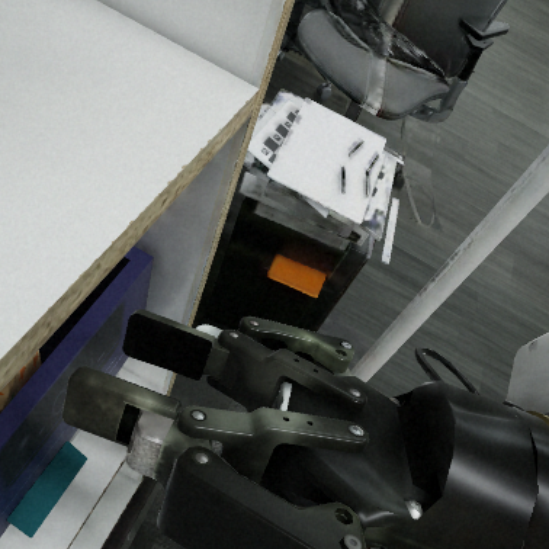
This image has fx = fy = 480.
Input: Relative to the camera, is the point at x=12, y=542 nearer than the point at x=53, y=432? Answer yes or no.
Output: no
Input: The point at x=391, y=381 — depth? Answer in centimetres. Leave out the unit.
Output: 152.2
Input: the depth at the point at x=324, y=19? Answer in centimetres. Leave out the unit.
Output: 182.0
Input: So is the point at x=138, y=159 further from the camera than 30cm, would you say? Answer yes or no.
Output: no
Input: How far away does the point at x=353, y=74 sit from the point where this was shot? Answer in centimetres. Leave out the unit.
Output: 163.6
Input: How far into the scene is the point at x=315, y=526, counting from the camera? Answer in centimetres. Leave out the unit.
Output: 12.4
